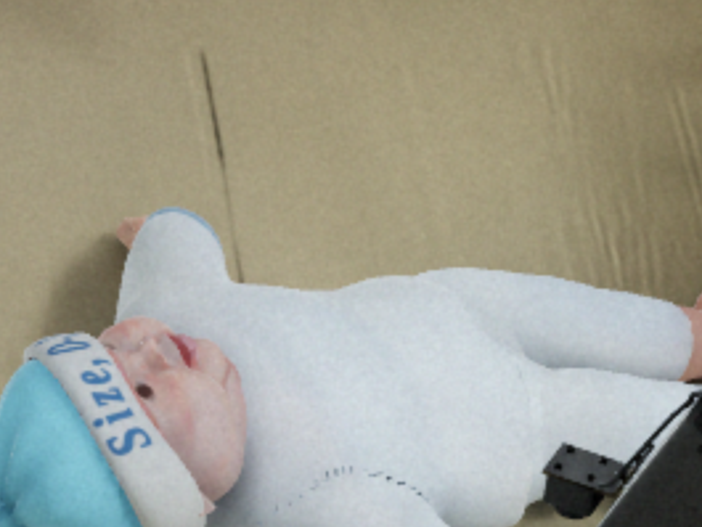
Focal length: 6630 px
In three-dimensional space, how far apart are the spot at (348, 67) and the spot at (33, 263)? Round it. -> About 0.3 meters.
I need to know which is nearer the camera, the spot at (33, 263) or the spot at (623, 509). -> The spot at (623, 509).
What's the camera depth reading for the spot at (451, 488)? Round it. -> About 3.3 meters.
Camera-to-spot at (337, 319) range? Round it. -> About 3.3 meters.
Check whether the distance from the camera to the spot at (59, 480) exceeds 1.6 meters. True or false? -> True.
